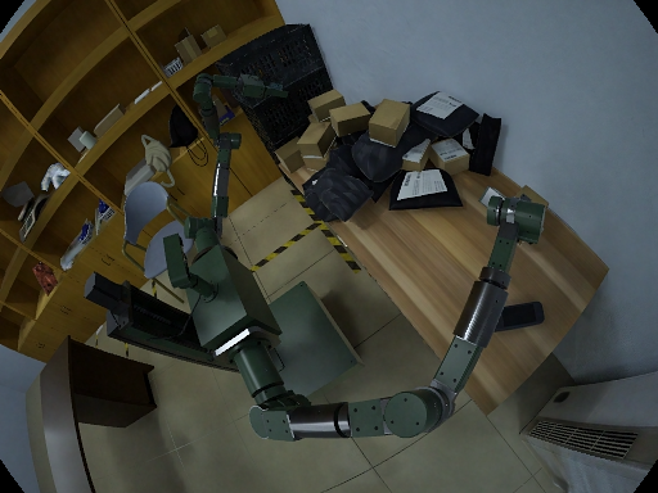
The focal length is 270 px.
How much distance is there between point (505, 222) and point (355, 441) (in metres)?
1.275

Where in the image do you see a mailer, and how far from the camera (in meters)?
(449,120), 0.706 meters

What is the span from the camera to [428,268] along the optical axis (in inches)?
28.12

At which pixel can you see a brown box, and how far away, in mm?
(390, 120), 725 mm

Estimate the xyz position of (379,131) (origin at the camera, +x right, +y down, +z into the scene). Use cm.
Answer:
(15.2, -34.4, 74.8)

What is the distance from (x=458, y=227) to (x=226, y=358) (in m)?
0.757

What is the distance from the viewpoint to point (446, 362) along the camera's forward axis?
0.350 metres

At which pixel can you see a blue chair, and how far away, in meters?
(151,195), 1.547 meters

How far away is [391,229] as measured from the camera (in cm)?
81.4

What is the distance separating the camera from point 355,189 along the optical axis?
2.628 ft

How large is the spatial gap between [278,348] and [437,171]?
103.9 centimetres

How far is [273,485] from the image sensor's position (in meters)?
1.061

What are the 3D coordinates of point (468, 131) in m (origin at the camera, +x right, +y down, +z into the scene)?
(0.465, -0.384, 0.763)

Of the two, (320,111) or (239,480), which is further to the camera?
(239,480)

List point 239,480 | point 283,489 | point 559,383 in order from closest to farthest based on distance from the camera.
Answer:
point 559,383
point 283,489
point 239,480

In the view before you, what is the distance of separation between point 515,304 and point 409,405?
0.475 m

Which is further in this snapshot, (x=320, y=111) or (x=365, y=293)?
(x=365, y=293)

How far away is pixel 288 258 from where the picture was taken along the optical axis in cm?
178.5

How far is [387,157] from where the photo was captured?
790mm

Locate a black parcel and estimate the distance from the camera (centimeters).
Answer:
[337, 194], 79.2 centimeters

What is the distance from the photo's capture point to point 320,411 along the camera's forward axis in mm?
401
